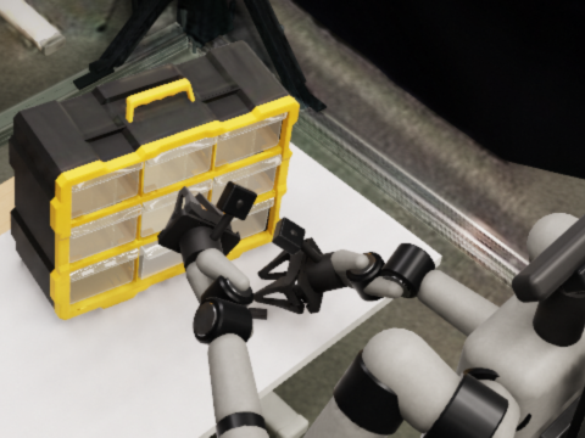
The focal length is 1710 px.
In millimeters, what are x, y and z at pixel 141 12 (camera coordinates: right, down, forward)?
(-339, -466, 3858)

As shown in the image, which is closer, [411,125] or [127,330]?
[127,330]

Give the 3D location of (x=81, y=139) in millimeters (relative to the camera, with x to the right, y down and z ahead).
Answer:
(-300, -113, 2425)

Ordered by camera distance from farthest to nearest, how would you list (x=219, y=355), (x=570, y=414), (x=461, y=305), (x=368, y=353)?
(x=461, y=305) > (x=219, y=355) > (x=570, y=414) > (x=368, y=353)

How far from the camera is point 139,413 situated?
8.181ft

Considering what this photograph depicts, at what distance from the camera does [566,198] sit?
12.471 feet

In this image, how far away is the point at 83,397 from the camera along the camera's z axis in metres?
2.50

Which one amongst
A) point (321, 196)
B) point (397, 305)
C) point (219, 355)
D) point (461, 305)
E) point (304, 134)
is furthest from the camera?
point (304, 134)

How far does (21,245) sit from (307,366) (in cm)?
96.1

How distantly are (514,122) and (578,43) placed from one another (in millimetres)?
254

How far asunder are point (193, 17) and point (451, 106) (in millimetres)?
624

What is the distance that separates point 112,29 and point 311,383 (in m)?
1.11

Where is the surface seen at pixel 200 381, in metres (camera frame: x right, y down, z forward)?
(-0.137, 0.242, 2.545)

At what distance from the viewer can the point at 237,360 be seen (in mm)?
2217

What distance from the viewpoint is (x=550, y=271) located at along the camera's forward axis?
188.8cm

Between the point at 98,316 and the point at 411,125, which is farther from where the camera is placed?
the point at 411,125

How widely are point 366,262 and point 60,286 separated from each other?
17.81 inches

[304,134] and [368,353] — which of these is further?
[304,134]

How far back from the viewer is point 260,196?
2.65 metres

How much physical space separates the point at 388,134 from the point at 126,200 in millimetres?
1481

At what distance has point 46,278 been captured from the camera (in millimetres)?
2538

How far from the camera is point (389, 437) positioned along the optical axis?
331.3 centimetres

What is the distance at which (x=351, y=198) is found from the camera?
2.84 m
